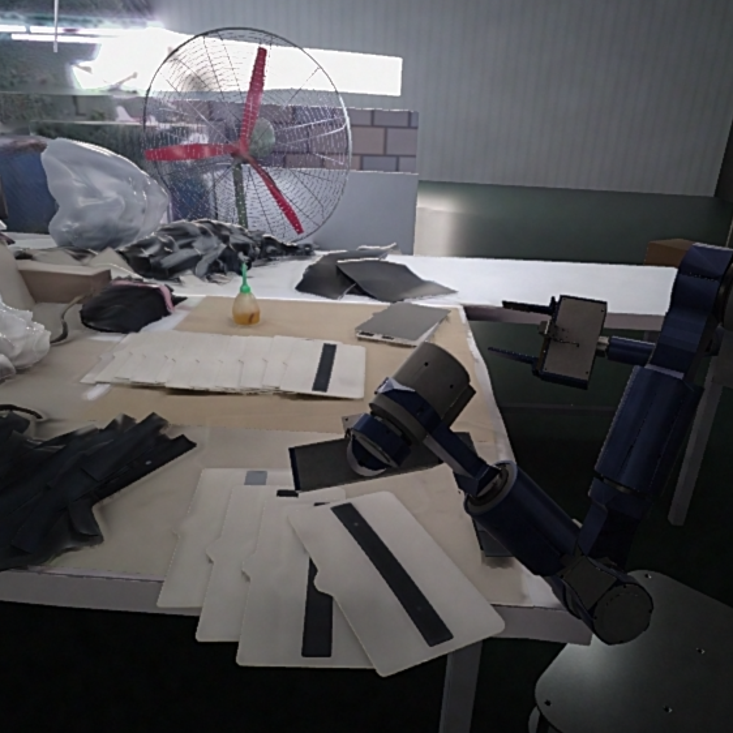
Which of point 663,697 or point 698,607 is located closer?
point 663,697

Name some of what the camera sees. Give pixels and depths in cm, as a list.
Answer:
- off-white flat panel [131, 369]: 125.0 cm
- large grey plastic bag [95, 194]: 207.9 cm
- white rectangular panel [381, 536]: 79.9 cm

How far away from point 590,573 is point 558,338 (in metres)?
0.605

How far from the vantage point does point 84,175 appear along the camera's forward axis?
85.49 inches

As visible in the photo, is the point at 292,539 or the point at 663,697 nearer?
the point at 292,539

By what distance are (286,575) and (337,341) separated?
0.810 metres

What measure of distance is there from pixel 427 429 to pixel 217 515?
1.497 feet

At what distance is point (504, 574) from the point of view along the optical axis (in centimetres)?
75.1

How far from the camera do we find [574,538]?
52.5 centimetres

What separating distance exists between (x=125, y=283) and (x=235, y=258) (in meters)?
0.464

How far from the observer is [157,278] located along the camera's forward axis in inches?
76.33

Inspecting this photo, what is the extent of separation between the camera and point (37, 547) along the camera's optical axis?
2.497 ft

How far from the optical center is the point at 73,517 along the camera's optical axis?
31.60 inches

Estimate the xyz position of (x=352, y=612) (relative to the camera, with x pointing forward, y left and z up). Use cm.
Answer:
(67.6, 1.5, -26.9)

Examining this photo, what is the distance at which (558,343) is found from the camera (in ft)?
3.548

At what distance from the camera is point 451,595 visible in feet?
2.330

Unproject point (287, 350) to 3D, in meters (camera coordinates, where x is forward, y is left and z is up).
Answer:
(1.375, 0.174, 0.036)

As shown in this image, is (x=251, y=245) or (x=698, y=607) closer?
(x=698, y=607)
